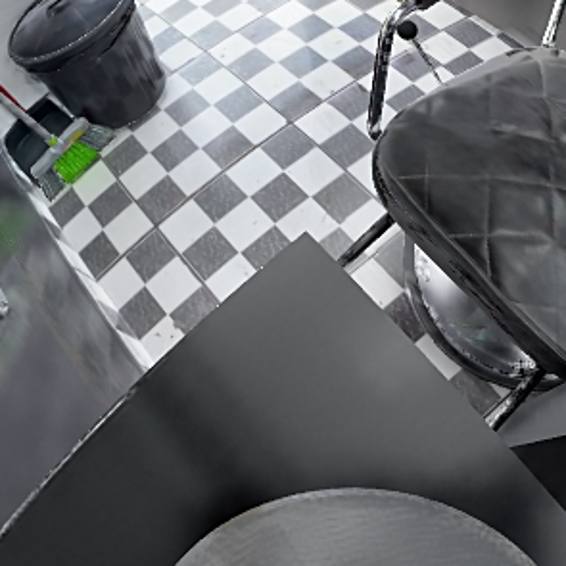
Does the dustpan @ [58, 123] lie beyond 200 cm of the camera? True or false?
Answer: False
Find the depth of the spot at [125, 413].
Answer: Close to 14 cm.
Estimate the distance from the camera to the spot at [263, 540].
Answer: It's 7 cm away.
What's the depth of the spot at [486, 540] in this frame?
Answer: Its depth is about 7 cm.
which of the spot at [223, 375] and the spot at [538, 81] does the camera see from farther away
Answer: The spot at [538, 81] is the farther one.
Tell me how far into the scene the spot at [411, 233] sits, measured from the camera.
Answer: 73 cm.
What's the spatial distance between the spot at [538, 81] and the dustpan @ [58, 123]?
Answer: Around 124 cm, point to point.
